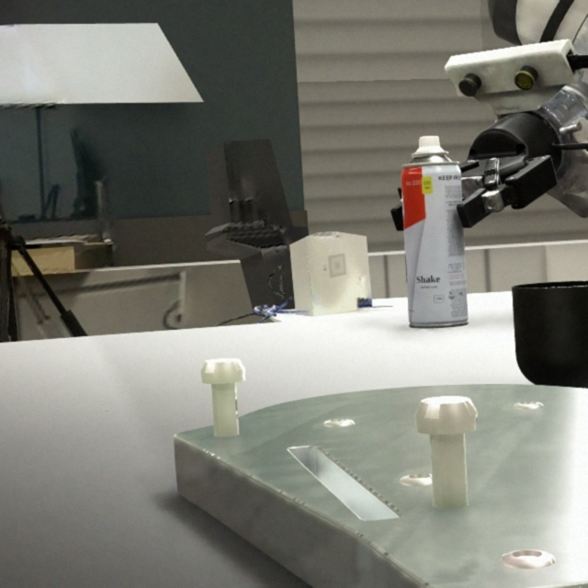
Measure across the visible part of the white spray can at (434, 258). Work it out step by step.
Actual span: about 16.6 cm
Edges: (428, 136), (438, 327)
Apparent span = sqrt((438 - 428)^2 + (327 - 136)^2) = 191 px
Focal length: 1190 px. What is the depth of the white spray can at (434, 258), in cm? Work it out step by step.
Depth = focal length * actual span / apparent span = 1190 * 16.6 / 191 = 103.4 cm
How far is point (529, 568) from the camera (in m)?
0.23
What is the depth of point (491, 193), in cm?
102.4
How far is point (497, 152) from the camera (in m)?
1.11
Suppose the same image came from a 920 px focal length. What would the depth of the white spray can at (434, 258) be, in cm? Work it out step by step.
Depth = focal length * actual span / apparent span = 920 * 16.6 / 191 = 80.0 cm
